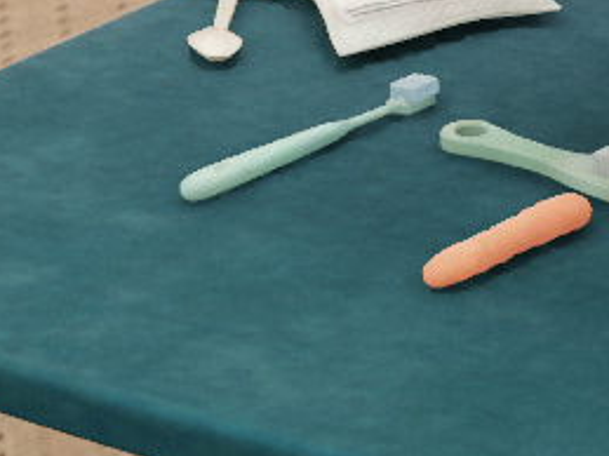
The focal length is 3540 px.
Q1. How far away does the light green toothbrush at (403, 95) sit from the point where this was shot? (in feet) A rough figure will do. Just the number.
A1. 6

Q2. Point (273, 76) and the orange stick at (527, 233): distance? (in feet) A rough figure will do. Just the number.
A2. 1

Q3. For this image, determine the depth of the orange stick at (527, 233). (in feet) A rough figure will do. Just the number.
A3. 6

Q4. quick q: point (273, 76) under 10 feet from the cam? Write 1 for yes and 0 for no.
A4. 1

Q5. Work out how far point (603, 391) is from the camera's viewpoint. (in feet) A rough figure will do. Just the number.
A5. 5

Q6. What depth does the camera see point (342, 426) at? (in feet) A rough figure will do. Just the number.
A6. 5

